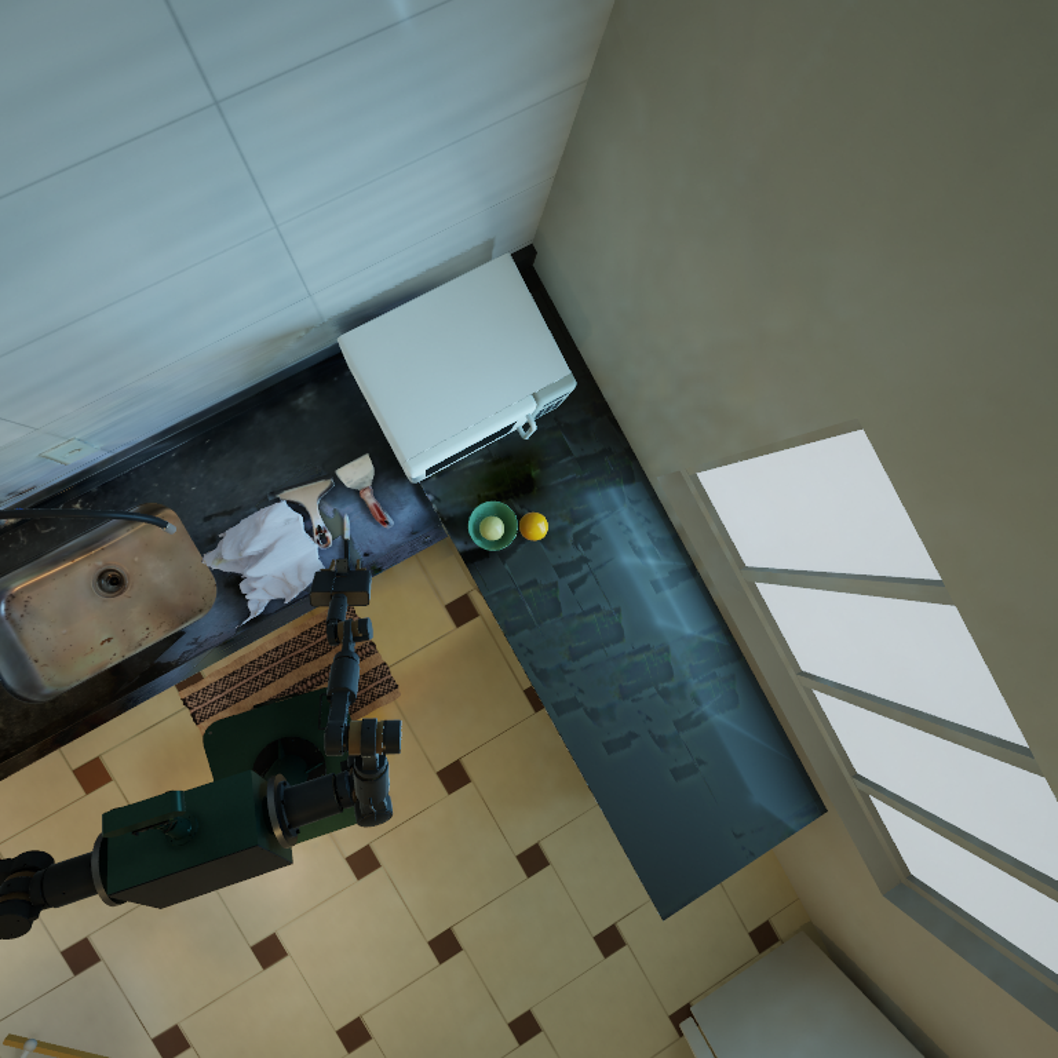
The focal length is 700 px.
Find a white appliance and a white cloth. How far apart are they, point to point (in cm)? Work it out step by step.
White appliance: at (429, 411), depth ≈ 162.8 cm
White cloth: at (244, 550), depth ≈ 178.0 cm
Gap across the image ≈ 59.2 cm
Depth gap = 178.0 - 162.8 = 15.2 cm
Distance = √(gap across the image² + depth gap²) = √(59.2² + 15.2²) = 61.1 cm
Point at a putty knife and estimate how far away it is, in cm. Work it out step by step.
Pixel: (357, 469)
Opposite edges: (350, 461), (386, 527)
Apparent span = √((386 - 350)² + (527 - 461)²) = 75 px
True span ≈ 20.5 cm
Depth = focal length · true span / apparent span = 700 · 20.5 / 75 = 191.3 cm
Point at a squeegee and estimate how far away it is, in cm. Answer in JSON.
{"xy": [296, 495], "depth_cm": 185.4}
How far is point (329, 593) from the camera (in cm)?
171.0
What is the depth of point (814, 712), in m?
1.931
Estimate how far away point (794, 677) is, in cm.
193.5
